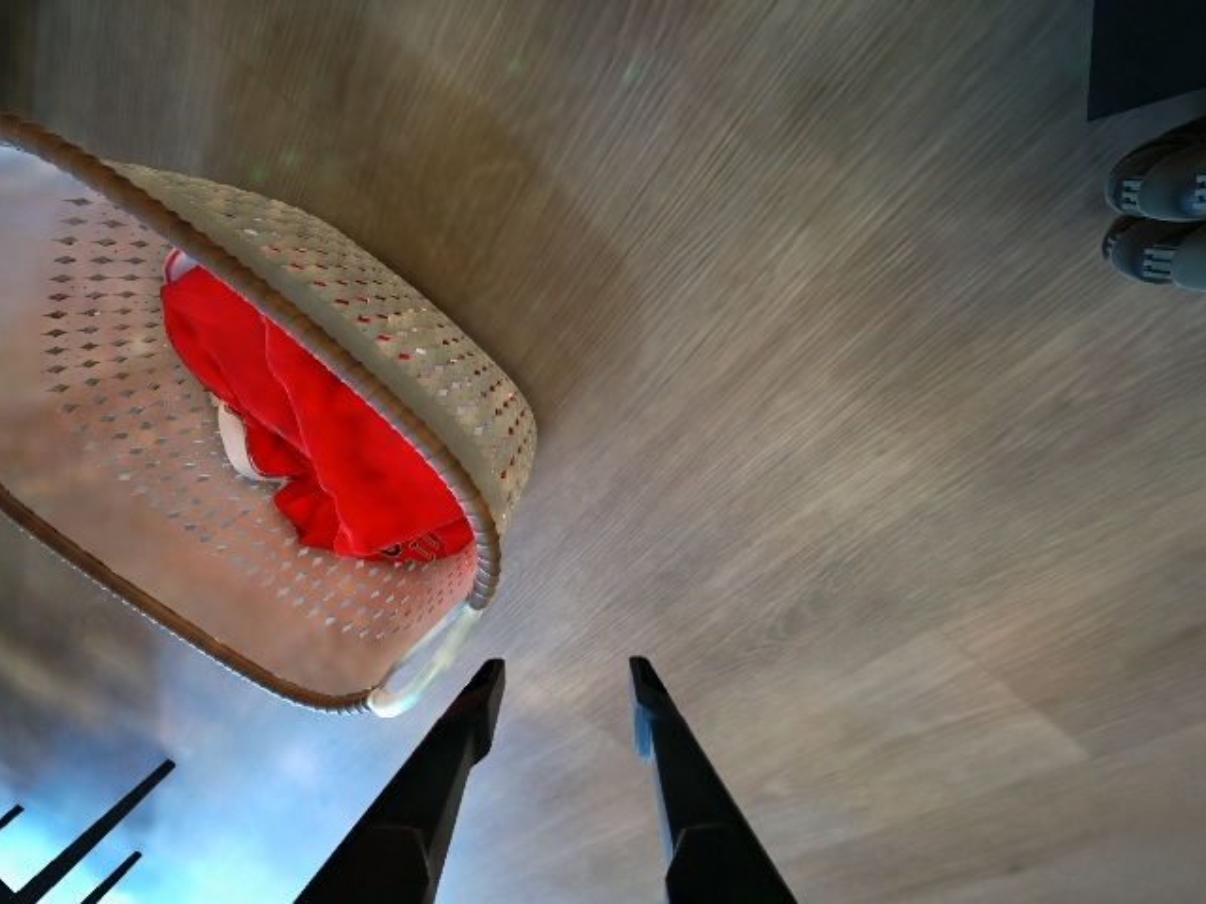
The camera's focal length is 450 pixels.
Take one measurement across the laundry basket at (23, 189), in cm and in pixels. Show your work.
Physical size ≈ 24.5 cm
Edges: (65, 561), (299, 209)
Apparent size = sqrt((299 - 65)^2 + (561 - 209)^2) = 423 px
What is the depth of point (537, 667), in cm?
44.5
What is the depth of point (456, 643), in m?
0.206
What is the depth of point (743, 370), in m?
0.288
